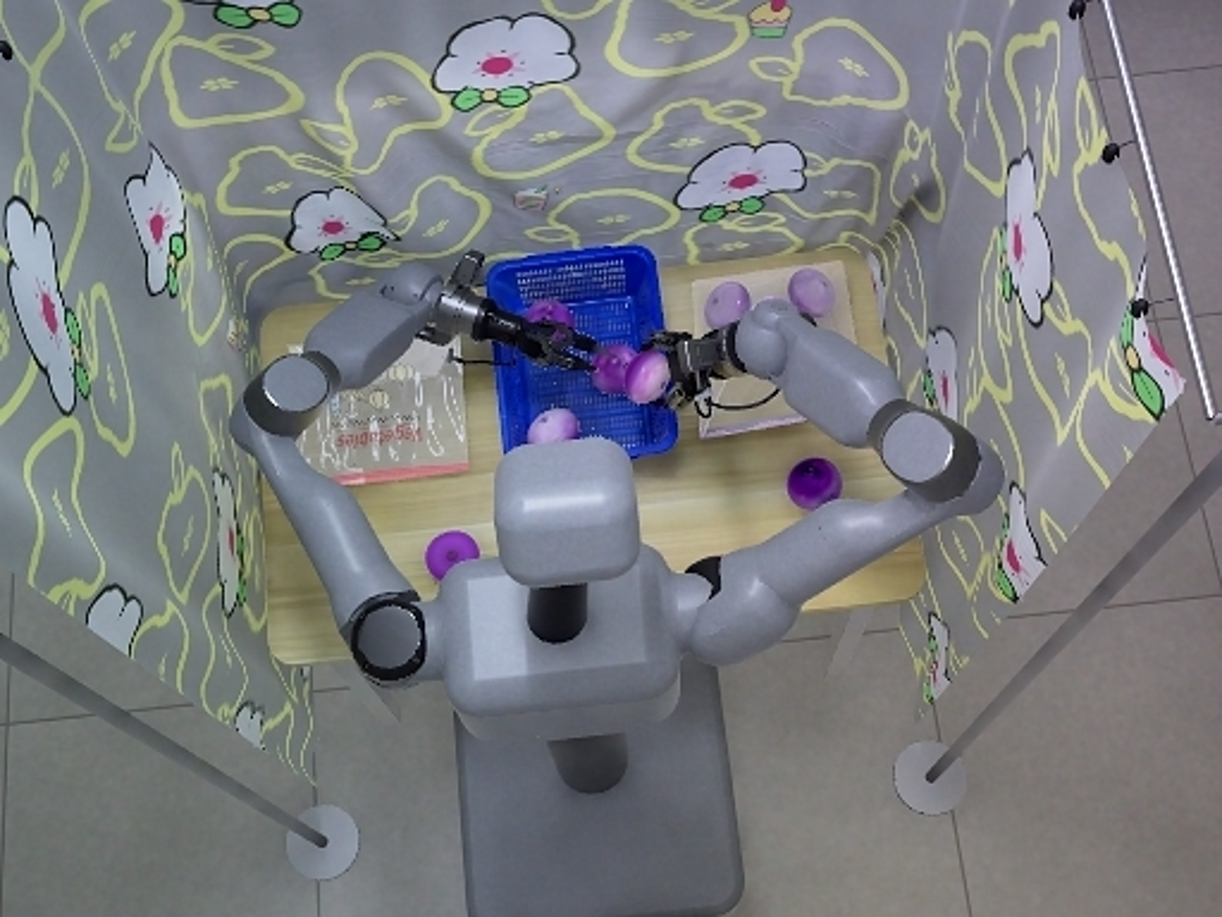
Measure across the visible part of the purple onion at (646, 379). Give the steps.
Real size ~ 7.5 cm
Edges: (646, 351), (646, 403)
Size in pixels = 403 - 351 = 52 px
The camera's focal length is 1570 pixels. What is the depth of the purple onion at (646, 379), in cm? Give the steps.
Depth = focal length * real size / size in pixels = 1570 * 7.5 / 52 = 226.4 cm
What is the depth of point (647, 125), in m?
2.189
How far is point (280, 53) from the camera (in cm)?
188.8
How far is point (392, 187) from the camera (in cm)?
219.8
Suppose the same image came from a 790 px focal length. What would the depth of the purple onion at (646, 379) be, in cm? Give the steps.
Depth = focal length * real size / size in pixels = 790 * 7.5 / 52 = 113.9 cm
